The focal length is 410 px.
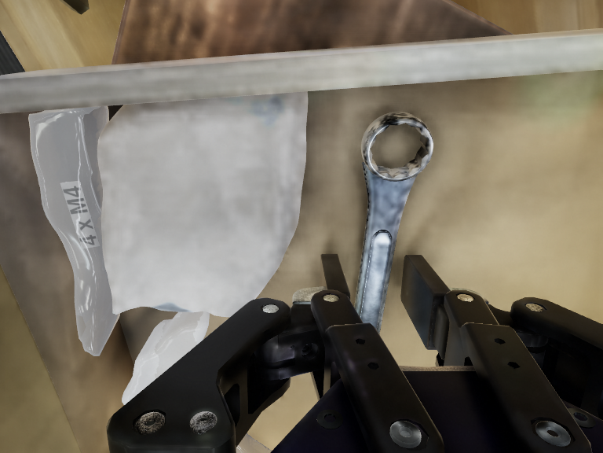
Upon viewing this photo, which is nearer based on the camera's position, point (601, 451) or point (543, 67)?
point (601, 451)

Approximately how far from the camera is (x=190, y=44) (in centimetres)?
13.9

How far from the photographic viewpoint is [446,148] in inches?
6.03

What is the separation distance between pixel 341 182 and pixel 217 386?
0.095 metres

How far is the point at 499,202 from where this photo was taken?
163mm

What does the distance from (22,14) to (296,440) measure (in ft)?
1.039

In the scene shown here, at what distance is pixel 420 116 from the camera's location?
0.486 feet

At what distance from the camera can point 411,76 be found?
0.315 feet

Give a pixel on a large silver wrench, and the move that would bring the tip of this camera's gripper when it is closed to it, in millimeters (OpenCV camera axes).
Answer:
(377,259), offset (2, -7, -6)

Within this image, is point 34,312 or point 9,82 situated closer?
point 9,82

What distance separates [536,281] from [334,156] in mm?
108

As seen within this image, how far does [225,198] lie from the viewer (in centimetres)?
13.2

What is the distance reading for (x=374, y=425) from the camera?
0.231ft

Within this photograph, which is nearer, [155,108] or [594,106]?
[155,108]

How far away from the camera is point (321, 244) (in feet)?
0.555

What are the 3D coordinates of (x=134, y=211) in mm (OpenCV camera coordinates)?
(-55, -5, 134)

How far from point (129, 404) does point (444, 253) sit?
0.134 m

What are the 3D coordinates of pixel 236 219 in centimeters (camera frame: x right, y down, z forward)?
(-2.2, -0.2, 13.5)
